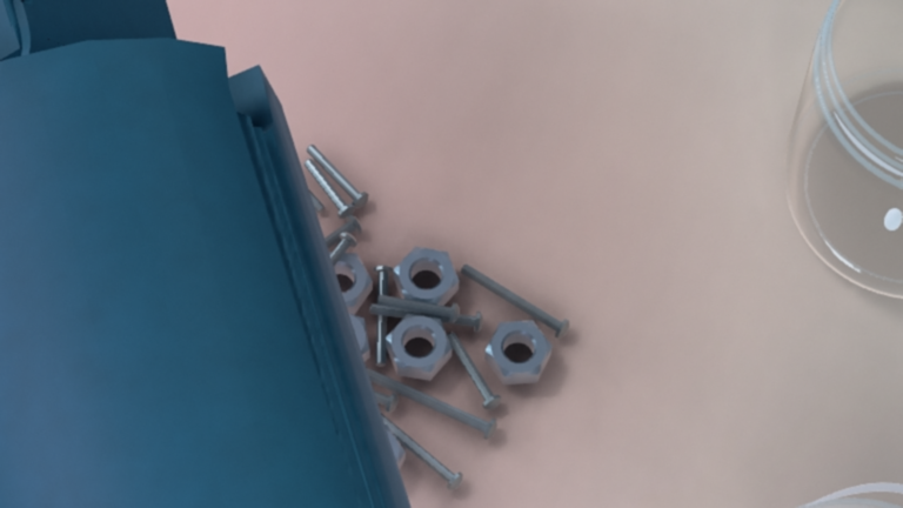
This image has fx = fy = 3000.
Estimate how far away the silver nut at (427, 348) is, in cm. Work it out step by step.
Real size ≈ 2.0 cm
Edges: (385, 341), (451, 352)
Size in pixels = √((451 − 385)² + (352 − 341)²) = 67 px
Distance from the camera = focal length × real size / size in pixels = 3000 × 2.0 / 67 = 89.6 cm
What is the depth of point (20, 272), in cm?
39.6
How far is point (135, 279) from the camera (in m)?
0.395
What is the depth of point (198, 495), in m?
0.383
